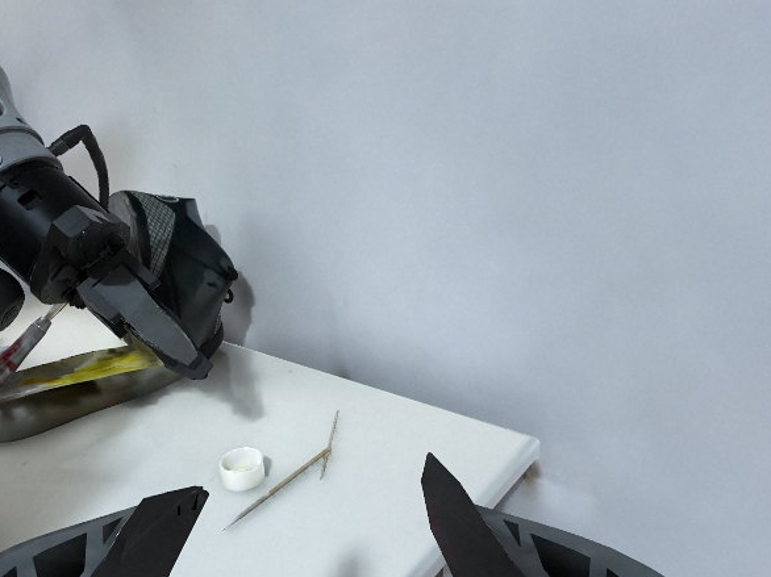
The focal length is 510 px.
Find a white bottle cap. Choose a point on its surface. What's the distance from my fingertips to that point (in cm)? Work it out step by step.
Where the fingertips would meet: at (311, 483), depth ≈ 11.9 cm
White bottle cap: at (241, 472), depth ≈ 35.5 cm
Forward = object depth − fingertip depth = 35.5 − 11.9 = 23.6 cm
Right of the fingertips ≈ -5.3 cm
Down from the fingertips ≈ 7.0 cm
Total distance = √(forward² + right² + down²) = √(23.6² + (-5.3)² + 7.0²) = 25.2 cm
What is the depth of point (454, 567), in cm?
10.1
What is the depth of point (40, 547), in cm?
7.9
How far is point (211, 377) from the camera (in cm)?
55.3
